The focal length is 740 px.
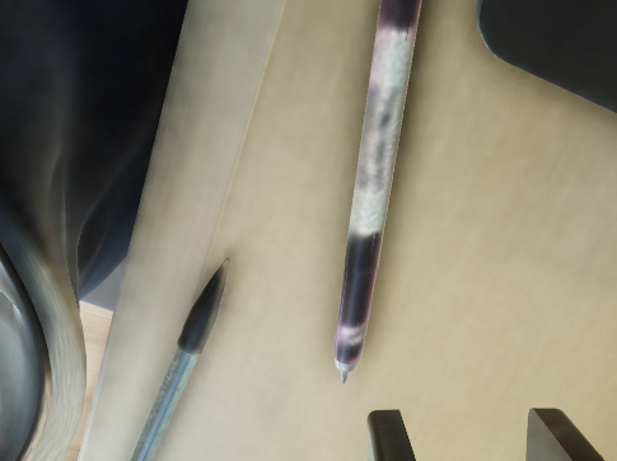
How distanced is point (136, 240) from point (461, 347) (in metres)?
0.113

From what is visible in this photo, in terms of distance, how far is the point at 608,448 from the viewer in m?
0.266

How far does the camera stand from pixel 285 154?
21.7 centimetres

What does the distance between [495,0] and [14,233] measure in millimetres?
127

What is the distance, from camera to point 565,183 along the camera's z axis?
0.723 feet

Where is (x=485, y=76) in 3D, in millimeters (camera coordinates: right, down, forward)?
(49, -43, 207)

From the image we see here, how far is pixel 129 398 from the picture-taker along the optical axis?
0.261 m

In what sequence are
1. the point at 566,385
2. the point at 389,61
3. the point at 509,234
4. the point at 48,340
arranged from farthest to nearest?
the point at 566,385 → the point at 509,234 → the point at 389,61 → the point at 48,340

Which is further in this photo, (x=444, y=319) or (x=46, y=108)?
(x=444, y=319)

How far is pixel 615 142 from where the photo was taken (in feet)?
0.704

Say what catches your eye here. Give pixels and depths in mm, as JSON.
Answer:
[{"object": "mottled pen", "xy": [398, 37], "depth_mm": 192}]

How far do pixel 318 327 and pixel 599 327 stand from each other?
0.093m

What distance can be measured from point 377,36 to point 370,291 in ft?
0.254

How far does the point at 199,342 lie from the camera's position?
0.236m

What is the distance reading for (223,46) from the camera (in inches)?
8.11

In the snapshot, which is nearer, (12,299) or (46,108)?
(12,299)

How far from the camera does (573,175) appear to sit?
219 millimetres

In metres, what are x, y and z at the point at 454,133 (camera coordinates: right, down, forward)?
(0.042, -0.028, 0.214)
